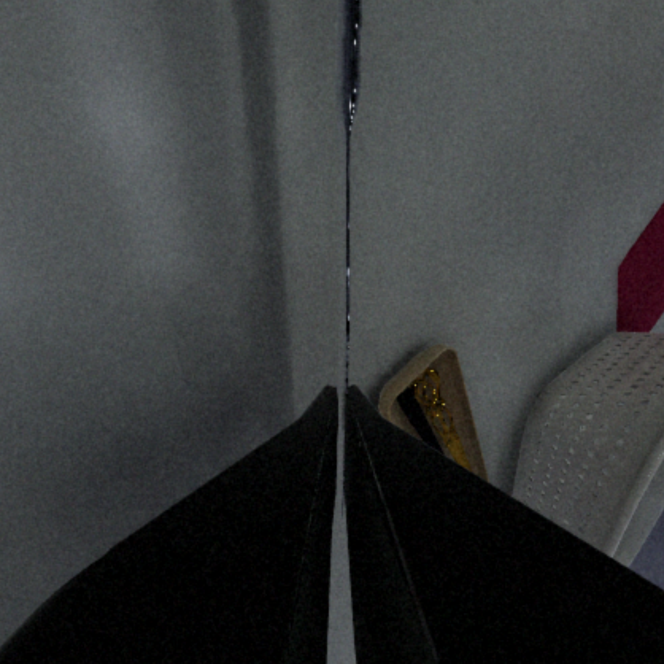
Does the white plastic basket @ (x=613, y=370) appear on the left or right relative to the tool tip? -> right
Tell me how much farther the gripper must advance to line up with the gold utensil @ (x=448, y=440). Measure in metres. -> 0.095
how far is the hand from the magenta napkin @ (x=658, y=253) at the finger tips
Measure in metres. -> 0.427
Is the gold utensil @ (x=448, y=440) right of the gripper or left of it? -> right
